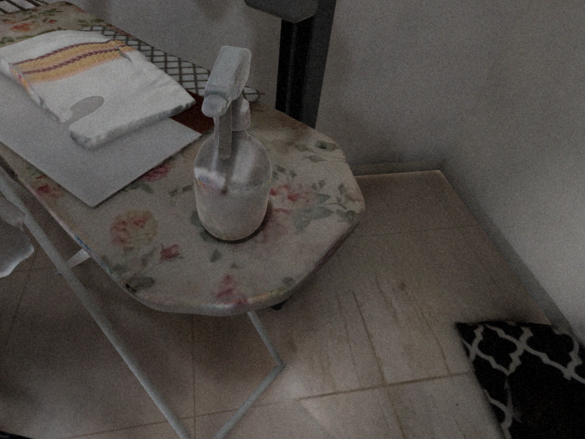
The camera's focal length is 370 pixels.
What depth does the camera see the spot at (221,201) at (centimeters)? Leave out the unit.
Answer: 34.5
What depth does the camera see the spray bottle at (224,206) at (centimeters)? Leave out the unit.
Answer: 35.0
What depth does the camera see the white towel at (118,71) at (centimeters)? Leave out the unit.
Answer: 62.6
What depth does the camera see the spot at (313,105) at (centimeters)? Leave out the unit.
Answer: 114.9
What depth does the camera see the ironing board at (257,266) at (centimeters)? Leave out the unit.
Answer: 40.3
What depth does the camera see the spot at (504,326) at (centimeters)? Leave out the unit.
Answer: 142.3
